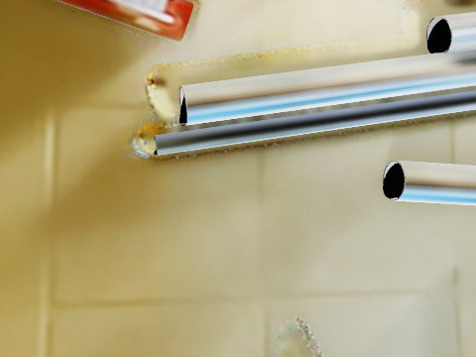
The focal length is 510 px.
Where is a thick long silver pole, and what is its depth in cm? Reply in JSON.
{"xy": [370, 78], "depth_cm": 25.8}
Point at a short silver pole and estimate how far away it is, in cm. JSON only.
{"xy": [456, 33], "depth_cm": 26.2}
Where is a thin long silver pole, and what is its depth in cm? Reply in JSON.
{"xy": [289, 126], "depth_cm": 26.4}
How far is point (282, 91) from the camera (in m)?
0.253
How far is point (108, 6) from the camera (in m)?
0.257
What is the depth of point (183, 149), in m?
0.259
